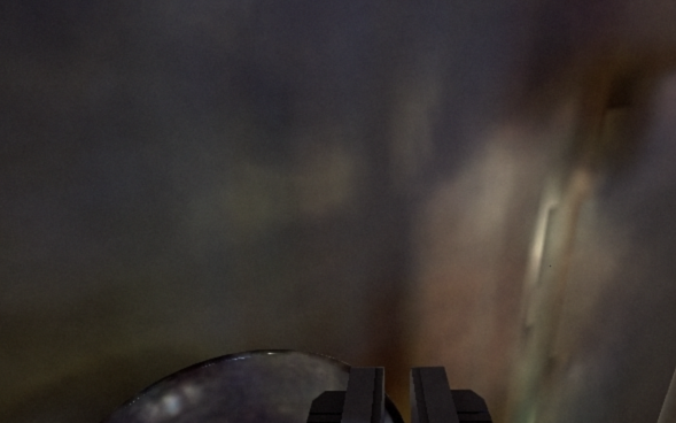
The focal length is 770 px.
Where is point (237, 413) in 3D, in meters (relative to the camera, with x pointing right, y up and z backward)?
(-0.024, -0.048, -0.185)

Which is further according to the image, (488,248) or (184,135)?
(488,248)

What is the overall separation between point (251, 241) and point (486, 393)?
0.115 meters

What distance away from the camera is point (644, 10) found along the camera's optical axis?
226 millimetres

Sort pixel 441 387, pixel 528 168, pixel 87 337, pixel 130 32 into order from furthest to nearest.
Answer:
1. pixel 528 168
2. pixel 87 337
3. pixel 130 32
4. pixel 441 387

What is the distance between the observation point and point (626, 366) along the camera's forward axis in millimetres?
299

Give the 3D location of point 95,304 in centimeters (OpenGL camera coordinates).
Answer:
(-6.6, -2.5, -21.2)

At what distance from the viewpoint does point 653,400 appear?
0.316 metres

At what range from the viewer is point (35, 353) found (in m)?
0.213

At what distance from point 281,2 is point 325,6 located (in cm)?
1.1

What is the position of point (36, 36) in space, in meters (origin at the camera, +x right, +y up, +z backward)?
(-0.067, 0.039, -0.177)

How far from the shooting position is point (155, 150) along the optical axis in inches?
7.77

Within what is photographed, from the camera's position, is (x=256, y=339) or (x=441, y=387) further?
(x=256, y=339)

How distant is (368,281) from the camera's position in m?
0.238

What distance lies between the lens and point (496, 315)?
263 mm

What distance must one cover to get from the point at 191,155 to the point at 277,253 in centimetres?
4.0

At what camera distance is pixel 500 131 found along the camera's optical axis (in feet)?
0.750

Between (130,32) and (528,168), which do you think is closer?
(130,32)

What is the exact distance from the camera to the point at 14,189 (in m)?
0.191

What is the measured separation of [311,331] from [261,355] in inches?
2.48

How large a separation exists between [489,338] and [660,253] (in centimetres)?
7.1

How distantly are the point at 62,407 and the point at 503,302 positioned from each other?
143mm

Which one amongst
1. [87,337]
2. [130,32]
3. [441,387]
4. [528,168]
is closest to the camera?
[441,387]
